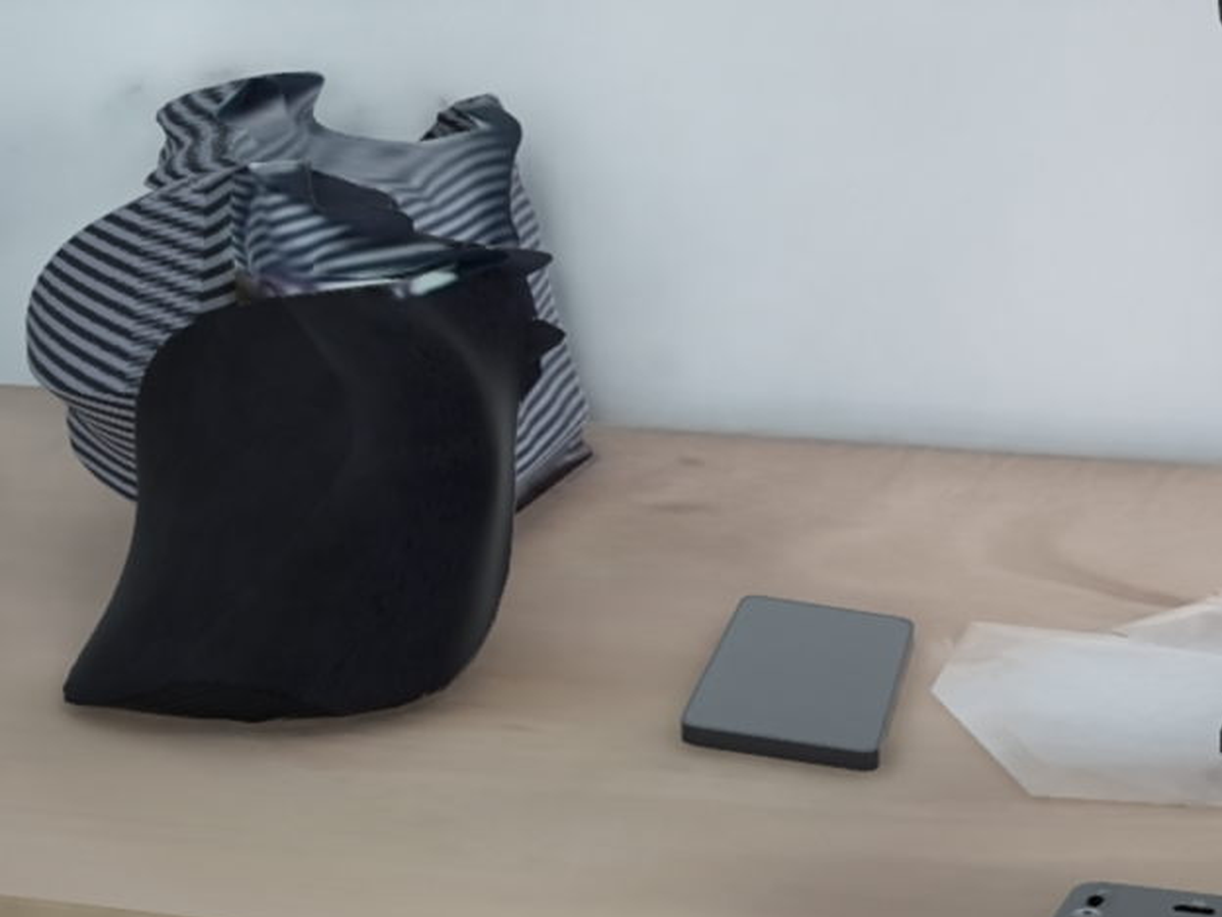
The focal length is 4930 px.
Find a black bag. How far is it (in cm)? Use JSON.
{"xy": [335, 498], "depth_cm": 188.7}
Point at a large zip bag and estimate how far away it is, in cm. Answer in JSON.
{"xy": [1097, 733], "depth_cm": 189.4}
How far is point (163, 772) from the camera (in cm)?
188.3
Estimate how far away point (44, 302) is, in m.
2.09
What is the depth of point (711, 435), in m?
2.27
